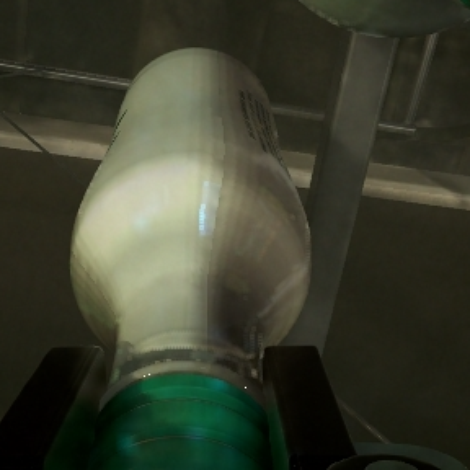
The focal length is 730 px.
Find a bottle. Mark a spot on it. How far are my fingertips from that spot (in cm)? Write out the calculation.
Where the fingertips would meet: at (185, 420), depth ≈ 10.5 cm
Bottle: at (162, 291), depth ≈ 11.5 cm
Forward = object depth − fingertip depth = 11.5 − 10.5 = 1.0 cm
Right of the fingertips ≈ -0.4 cm
Down from the fingertips ≈ -1.8 cm
Straight-line distance = √(forward² + right² + down²) = √(1.0² + (-0.4)² + (-1.8)²) = 2.1 cm
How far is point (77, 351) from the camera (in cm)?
9.7
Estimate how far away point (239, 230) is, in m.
0.126
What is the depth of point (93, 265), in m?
0.131
